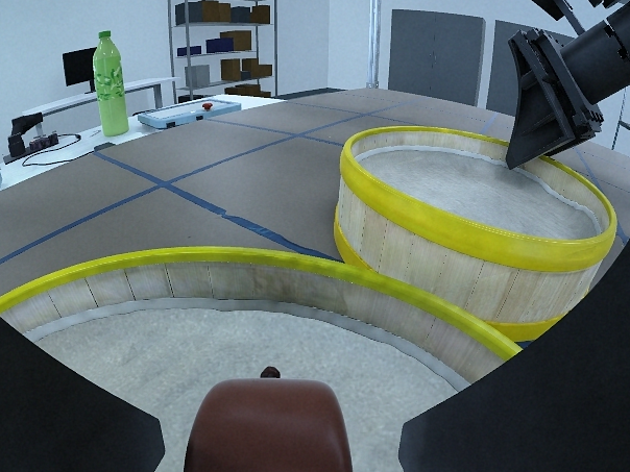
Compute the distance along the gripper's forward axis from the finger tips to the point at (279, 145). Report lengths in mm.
Roughly 379 millimeters ahead of the tips.

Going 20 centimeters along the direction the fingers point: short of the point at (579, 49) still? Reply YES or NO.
NO

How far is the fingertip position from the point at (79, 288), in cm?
Around 9.8 centimeters to the point at (79, 288).

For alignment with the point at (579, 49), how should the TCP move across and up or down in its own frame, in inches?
The gripper should go 9.0 inches right and 7.7 inches up.

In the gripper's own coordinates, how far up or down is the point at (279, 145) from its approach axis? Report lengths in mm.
It's 174 millimeters up in the gripper's frame.

